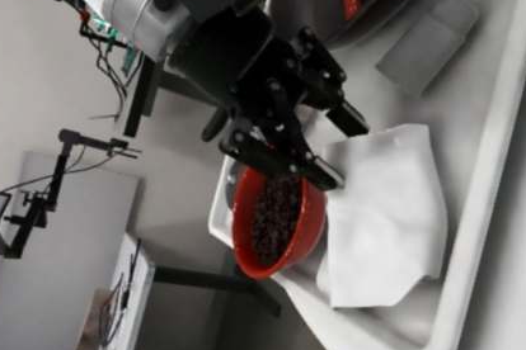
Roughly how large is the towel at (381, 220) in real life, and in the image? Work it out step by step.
True span ≈ 13.0 cm
Edge pixels: (381, 131), (381, 305)
Apparent span = 305 − 131 = 174 px
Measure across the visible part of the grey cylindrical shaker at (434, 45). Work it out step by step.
True span ≈ 3.9 cm
Edge pixels: (411, 26), (449, 58)
Apparent span = √((449 − 411)² + (58 − 26)²) = 50 px
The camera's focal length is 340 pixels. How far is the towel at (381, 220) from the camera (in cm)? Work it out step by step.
Depth = focal length × true span / apparent span = 340 × 13.0 / 174 = 25.4 cm
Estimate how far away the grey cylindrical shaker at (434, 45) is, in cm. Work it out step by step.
Depth = focal length × true span / apparent span = 340 × 3.9 / 50 = 26.5 cm
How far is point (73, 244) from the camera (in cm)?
173.7
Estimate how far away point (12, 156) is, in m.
1.624
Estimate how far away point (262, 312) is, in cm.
174.7
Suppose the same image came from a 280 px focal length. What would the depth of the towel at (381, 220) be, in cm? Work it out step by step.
Depth = focal length × true span / apparent span = 280 × 13.0 / 174 = 20.9 cm
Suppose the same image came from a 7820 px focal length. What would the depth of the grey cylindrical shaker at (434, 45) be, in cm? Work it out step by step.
Depth = focal length × true span / apparent span = 7820 × 3.9 / 50 = 610.0 cm
